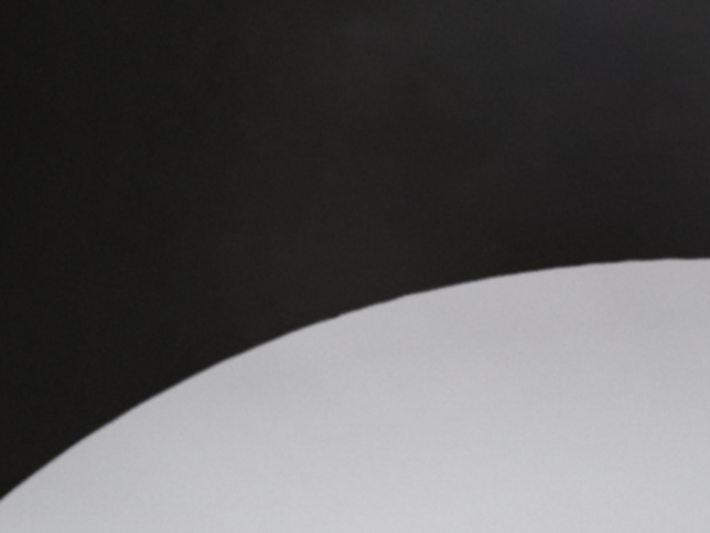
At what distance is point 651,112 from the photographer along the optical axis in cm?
97.8

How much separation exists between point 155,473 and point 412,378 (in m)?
0.162

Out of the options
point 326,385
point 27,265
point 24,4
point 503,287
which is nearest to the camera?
point 326,385

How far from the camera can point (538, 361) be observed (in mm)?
752

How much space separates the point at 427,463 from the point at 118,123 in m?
0.538

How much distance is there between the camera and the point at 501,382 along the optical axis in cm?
73.5

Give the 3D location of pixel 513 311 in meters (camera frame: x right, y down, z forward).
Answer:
(0.100, 0.028, 0.798)

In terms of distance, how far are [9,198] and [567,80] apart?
1.717ft

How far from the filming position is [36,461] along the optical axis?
1337 mm

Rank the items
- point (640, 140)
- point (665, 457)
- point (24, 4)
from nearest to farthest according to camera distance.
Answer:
1. point (665, 457)
2. point (640, 140)
3. point (24, 4)

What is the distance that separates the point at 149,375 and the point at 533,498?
65.8cm

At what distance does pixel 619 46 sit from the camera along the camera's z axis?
0.957 meters

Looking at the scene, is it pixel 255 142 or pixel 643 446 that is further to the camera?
pixel 255 142

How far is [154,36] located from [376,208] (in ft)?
0.767

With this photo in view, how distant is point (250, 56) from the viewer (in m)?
1.033

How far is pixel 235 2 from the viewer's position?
1.011m

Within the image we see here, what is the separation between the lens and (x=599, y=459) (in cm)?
67.5

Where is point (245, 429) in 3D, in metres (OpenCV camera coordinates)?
(-0.061, 0.090, 0.697)

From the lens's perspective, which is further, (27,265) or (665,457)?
(27,265)

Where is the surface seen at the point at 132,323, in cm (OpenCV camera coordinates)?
(-21.3, 5.4, 120.8)

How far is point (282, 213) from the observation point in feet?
3.623

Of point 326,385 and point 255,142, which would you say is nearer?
point 326,385

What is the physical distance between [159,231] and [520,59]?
0.370 m
